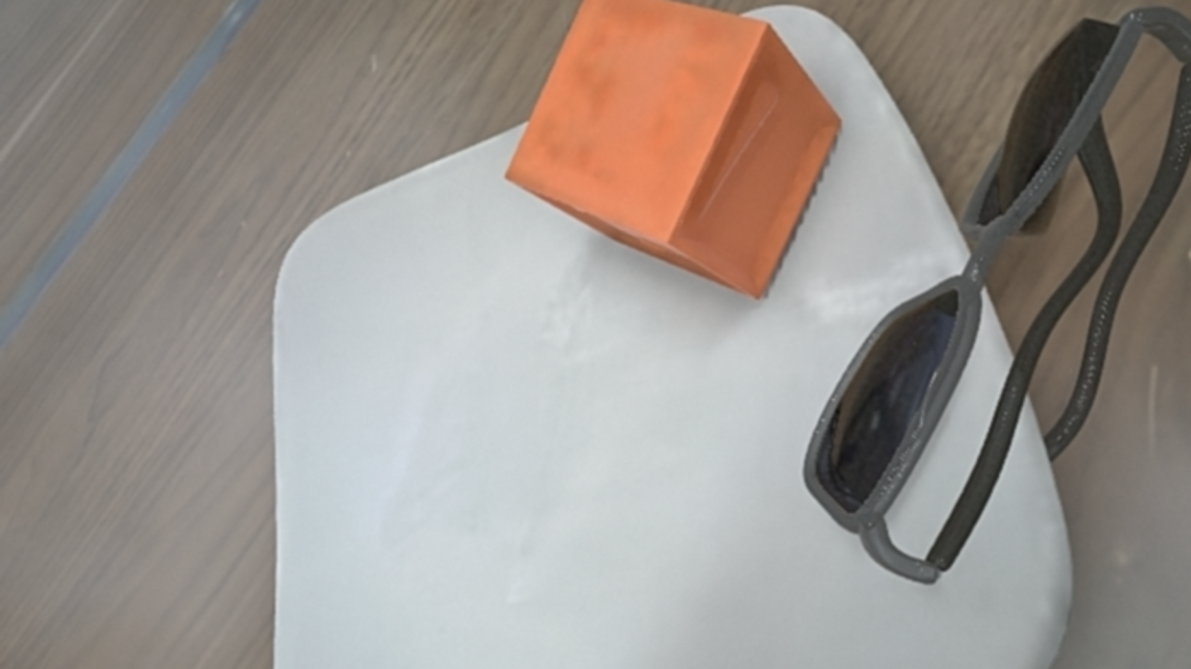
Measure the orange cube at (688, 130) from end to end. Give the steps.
Actual size ≈ 7.5 cm
Endpoints: (553, 69), (812, 186)
Size in pixels = sqrt((812 - 553)^2 + (186 - 69)^2) = 284 px
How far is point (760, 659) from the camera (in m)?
0.208
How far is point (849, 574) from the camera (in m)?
0.206
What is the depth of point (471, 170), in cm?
29.6
